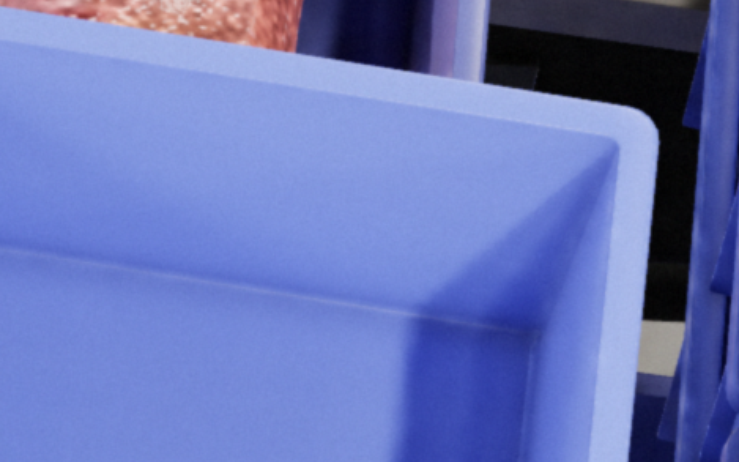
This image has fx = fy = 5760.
**Question:** How much depth separates the spot at x=601, y=202 from the spot at x=249, y=29 in cm?
**Answer:** 57 cm.

**Question:** what depth is the spot at x=8, y=126 at
(Unit: cm)
**Answer:** 239 cm.

**Question:** depth check: the spot at x=399, y=74 beyond the spot at x=690, y=301? (yes/no)
**Answer:** No.

**Question:** Please tell me the depth of the spot at x=497, y=134 as seen from the camera. (Unit: cm)
**Answer:** 236 cm.

**Question:** please estimate depth for the spot at x=308, y=100
(Unit: cm)
**Answer:** 235 cm.

